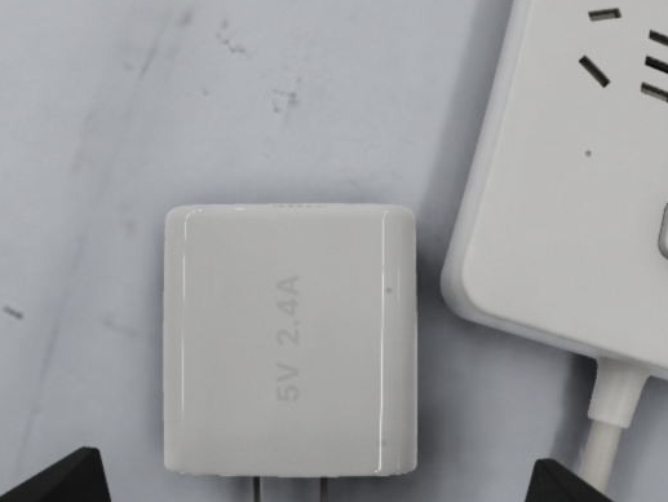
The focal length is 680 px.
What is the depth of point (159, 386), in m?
0.148
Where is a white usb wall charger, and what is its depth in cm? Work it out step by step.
Position in the image: (300, 316)
Edge pixels: (290, 204), (290, 477)
Size in pixels = 477 - 204 = 273 px
Real size: about 4.9 cm
Depth = focal length * real size / size in pixels = 680 * 4.9 / 273 = 12.2 cm
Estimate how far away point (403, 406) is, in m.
0.120
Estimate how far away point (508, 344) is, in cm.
14.7
